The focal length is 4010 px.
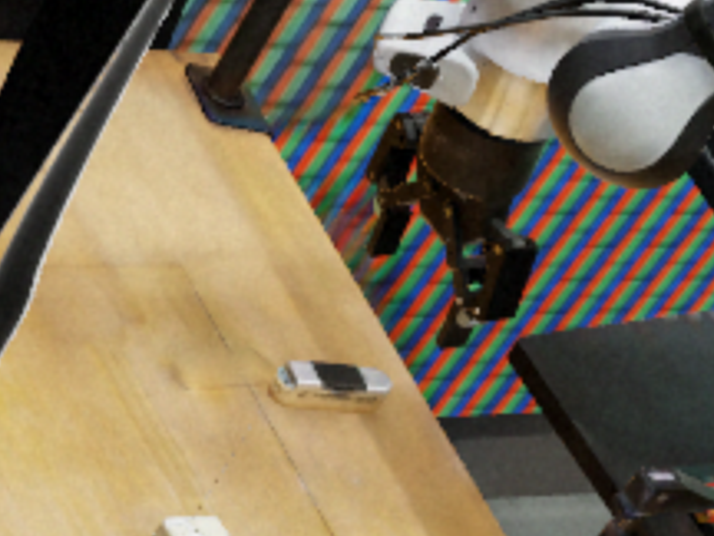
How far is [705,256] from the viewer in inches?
148.75

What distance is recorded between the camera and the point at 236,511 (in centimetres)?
256.6

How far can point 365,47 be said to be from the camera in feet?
10.692

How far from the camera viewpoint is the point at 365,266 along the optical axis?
3519 mm

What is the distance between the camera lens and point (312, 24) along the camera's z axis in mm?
3201

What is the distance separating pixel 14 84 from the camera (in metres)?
1.947

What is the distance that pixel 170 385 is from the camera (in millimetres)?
2628

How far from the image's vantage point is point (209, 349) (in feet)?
8.779

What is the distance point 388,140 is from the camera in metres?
2.599
